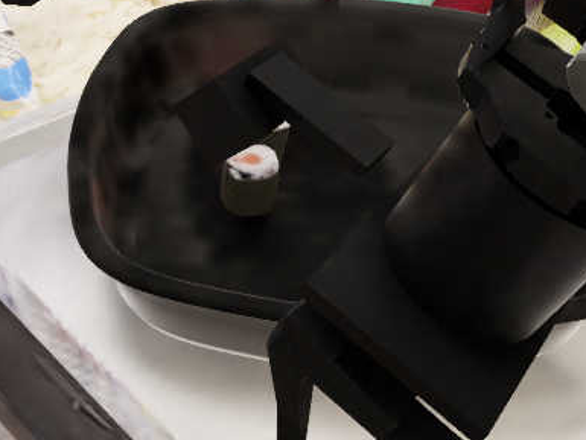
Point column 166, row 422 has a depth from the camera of 46.4 centimetres.
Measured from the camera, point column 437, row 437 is 30.7 centimetres away.
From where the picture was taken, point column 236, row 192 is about 56.6 centimetres away.
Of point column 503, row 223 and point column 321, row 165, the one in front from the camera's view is point column 503, row 223.
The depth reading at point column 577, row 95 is 23.5 centimetres.
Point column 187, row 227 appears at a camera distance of 56.8 centimetres.
